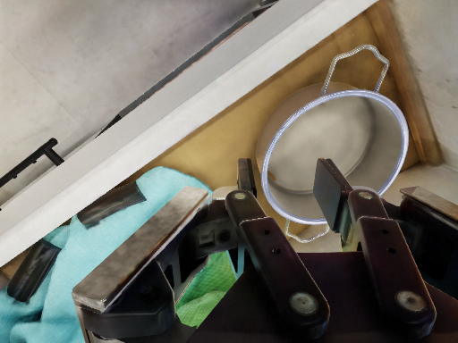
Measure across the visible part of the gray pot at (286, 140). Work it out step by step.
Physical size ~ 9.3 cm
Opposite edges: (264, 191), (393, 101)
Size in the image = sqrt((393 - 264)**2 + (191 - 101)**2) = 157 px
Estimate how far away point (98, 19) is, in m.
0.615
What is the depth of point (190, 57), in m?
0.657
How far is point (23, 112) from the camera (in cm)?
67.1
